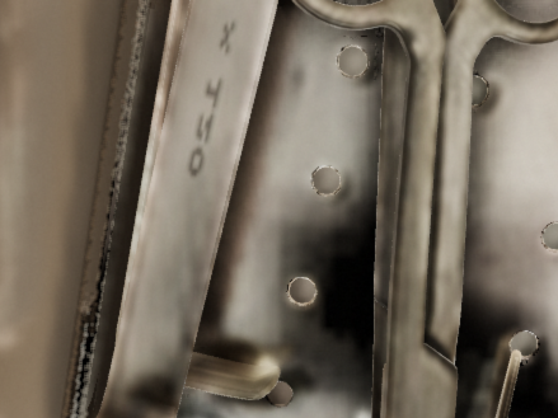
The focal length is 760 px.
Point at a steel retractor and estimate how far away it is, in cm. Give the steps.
Location: (162, 282)
Endpoints: (143, 214), (220, 233)
Span in pixels = sqrt((220 - 143)**2 + (233 - 214)**2) = 79 px
Real span ~ 1.2 cm
Distance from the camera = focal length * real span / span in pixels = 760 * 1.2 / 79 = 11.5 cm
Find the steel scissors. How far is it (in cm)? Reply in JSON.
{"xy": [412, 318], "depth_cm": 11.4}
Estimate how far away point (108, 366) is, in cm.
13.7
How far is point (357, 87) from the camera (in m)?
0.123
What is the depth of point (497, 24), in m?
0.110
